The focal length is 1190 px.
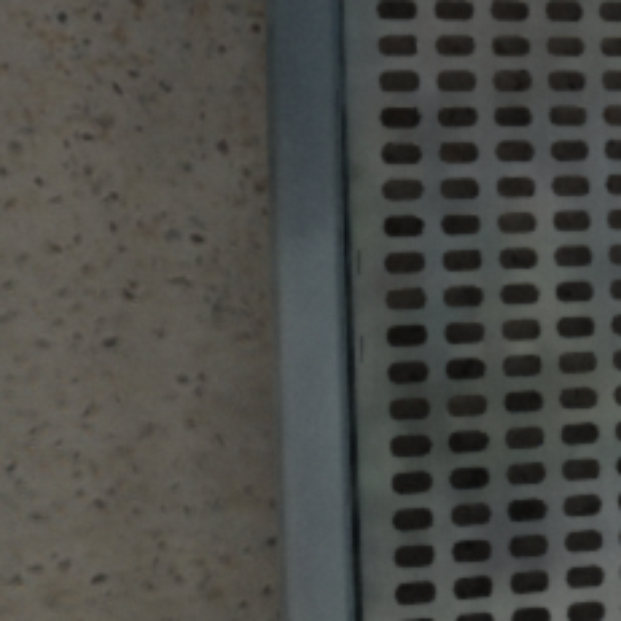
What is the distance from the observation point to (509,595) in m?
0.319

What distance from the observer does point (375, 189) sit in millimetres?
308

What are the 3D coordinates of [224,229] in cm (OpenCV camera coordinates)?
(-2.2, -2.1, 30.6)

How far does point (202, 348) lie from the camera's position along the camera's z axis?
306 mm

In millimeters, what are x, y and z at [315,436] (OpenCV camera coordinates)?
(1, 21, 202)

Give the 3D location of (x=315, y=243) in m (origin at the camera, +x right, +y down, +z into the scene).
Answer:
(0.001, -0.011, 0.201)

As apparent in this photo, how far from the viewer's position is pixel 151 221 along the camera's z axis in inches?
11.88

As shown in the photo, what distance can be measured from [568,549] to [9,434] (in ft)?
0.501

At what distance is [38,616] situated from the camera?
29.8cm

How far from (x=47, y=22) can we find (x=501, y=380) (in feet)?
0.490

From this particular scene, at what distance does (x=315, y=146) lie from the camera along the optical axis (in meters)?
0.201

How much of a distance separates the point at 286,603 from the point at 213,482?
0.347 ft

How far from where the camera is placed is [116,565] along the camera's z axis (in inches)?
11.89

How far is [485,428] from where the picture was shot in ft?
1.039

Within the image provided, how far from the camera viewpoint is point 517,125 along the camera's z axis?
0.324 meters
